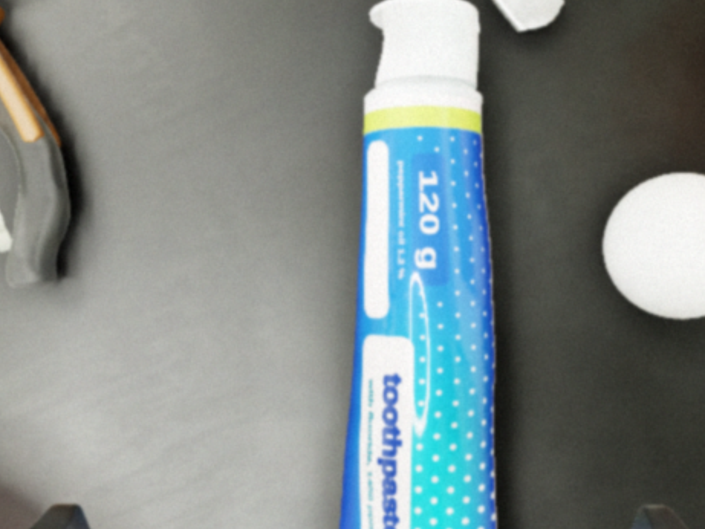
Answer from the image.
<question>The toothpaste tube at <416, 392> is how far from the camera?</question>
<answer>Roughly 7.4 in.</answer>
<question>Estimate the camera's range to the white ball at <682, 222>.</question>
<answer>Roughly 7.0 in.</answer>
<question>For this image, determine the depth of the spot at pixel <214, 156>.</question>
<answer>Roughly 8.7 in.</answer>
